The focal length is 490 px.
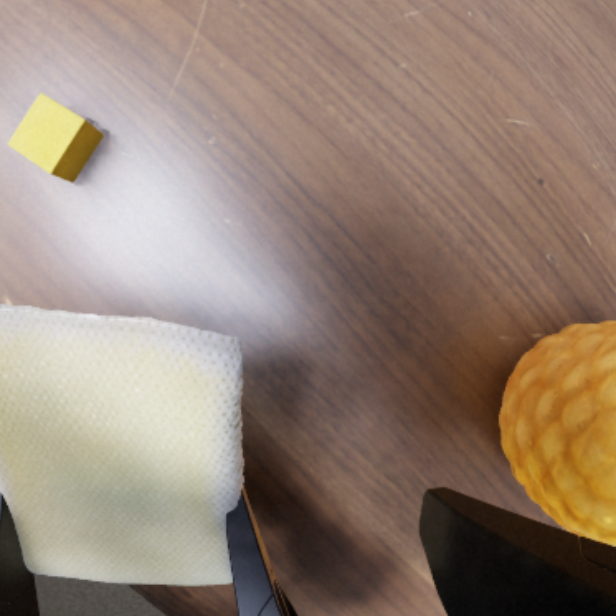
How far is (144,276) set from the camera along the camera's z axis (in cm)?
19.0

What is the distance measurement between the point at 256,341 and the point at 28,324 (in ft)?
0.34

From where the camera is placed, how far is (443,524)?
79 mm

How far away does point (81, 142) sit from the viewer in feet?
0.55

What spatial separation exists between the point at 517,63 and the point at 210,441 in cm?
21.0

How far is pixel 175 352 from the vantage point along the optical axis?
0.344 ft

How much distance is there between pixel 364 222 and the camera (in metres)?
0.20

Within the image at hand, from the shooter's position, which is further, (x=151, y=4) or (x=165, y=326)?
(x=151, y=4)

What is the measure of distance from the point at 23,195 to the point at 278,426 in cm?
14.9

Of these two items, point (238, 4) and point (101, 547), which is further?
point (238, 4)

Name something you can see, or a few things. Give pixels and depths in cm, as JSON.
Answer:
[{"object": "bumpy orange ball", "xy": [585, 400], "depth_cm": 14.2}, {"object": "yellow block", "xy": [50, 149], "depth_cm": 15.7}]

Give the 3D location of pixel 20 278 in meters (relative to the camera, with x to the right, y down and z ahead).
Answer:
(-0.124, -0.012, 0.185)

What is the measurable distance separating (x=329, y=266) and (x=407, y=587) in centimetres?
16.5

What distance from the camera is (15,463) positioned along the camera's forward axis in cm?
11.3

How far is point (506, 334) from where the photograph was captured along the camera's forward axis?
20.8 cm

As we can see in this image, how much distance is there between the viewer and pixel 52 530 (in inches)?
5.02

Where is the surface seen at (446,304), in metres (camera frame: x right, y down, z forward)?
(0.060, -0.001, 0.204)
